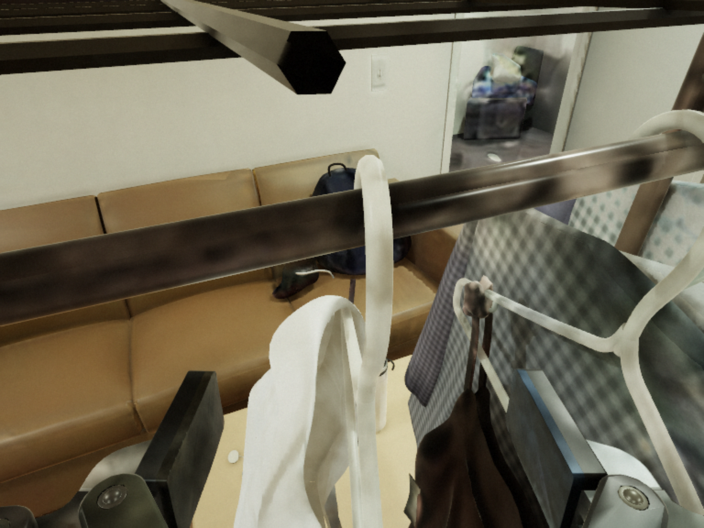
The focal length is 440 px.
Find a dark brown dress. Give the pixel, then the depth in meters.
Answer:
(454, 469), 0.425 meters

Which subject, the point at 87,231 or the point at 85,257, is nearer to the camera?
the point at 85,257

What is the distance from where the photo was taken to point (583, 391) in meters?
0.320

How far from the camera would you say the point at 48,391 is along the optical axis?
4.433ft

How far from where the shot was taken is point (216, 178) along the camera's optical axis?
180.2 cm

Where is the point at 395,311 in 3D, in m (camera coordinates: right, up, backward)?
(0.164, -0.178, -1.647)

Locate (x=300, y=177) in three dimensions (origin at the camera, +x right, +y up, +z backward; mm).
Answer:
(-225, 377, -1900)

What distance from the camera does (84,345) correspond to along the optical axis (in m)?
1.551

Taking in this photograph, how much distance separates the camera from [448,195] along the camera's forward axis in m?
0.130

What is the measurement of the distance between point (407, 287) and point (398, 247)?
0.641 feet

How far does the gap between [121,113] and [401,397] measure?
1.438 m

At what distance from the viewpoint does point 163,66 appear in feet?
5.319

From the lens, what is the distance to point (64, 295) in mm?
100

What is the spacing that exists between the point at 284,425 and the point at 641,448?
0.732 ft

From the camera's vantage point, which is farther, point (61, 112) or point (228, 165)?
point (228, 165)

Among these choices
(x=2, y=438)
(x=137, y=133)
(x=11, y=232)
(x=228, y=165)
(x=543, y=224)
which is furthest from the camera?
(x=228, y=165)

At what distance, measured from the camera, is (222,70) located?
1.709 metres

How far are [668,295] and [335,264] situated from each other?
167.6cm
